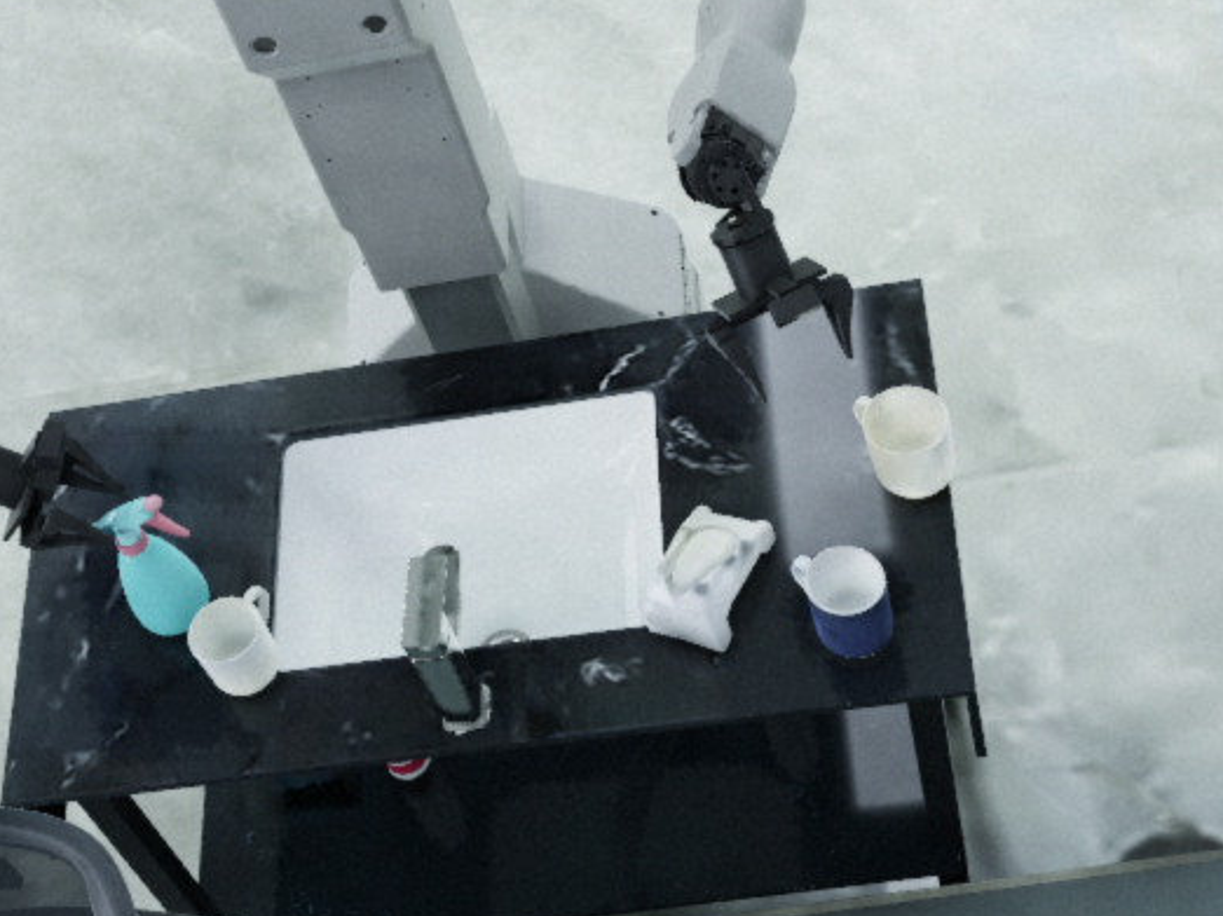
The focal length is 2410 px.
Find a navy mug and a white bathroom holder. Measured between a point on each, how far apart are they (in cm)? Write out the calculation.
Navy mug: at (839, 617), depth: about 228.8 cm
White bathroom holder: at (701, 603), depth: about 235.3 cm
Offset across the image: about 12.5 cm
Depth offset = 235.3 - 228.8 = 6.5 cm
Total distance = sqrt(offset across the image^2 + depth offset^2) = sqrt(12.5^2 + 6.5^2) = 14.1 cm
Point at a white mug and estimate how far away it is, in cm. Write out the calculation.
Position in the image: (907, 469)
Edge pixels: (892, 389), (931, 494)
Span in the image = sqrt((931 - 892)^2 + (494 - 389)^2) = 112 px
True span: about 11.3 cm
Depth = focal length * true span / span in the image = 2410 * 11.3 / 112 = 243.2 cm
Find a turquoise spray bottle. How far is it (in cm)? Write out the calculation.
Position in the image: (165, 572)
Edge pixels: (131, 606), (193, 565)
Span in the image = sqrt((193 - 131)^2 + (606 - 565)^2) = 74 px
True span: about 7.8 cm
Depth = focal length * true span / span in the image = 2410 * 7.8 / 74 = 254.0 cm
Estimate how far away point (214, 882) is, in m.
2.995
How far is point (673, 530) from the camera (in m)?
2.497
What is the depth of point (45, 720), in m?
2.561
